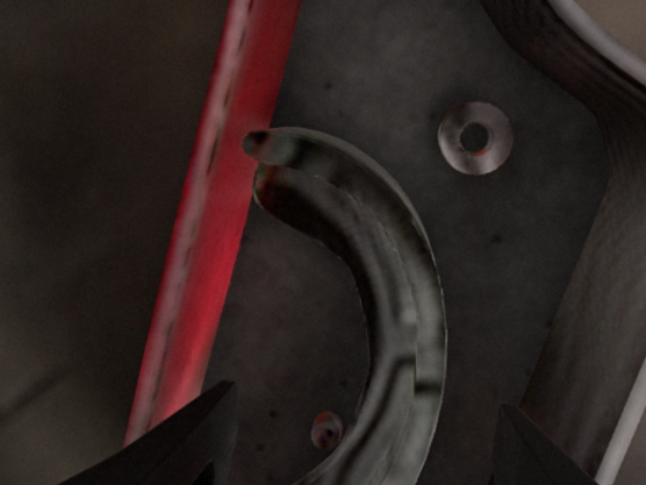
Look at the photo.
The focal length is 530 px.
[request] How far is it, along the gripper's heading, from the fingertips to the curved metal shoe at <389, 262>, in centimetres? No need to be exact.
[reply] ~2 centimetres
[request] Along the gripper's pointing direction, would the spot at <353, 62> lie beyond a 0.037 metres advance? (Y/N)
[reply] Y
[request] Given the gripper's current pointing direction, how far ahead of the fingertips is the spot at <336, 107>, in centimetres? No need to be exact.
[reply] ~5 centimetres
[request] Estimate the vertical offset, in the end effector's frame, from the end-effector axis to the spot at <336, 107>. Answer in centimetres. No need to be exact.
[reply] 5 centimetres up
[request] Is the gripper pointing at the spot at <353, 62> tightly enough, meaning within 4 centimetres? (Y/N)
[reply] N
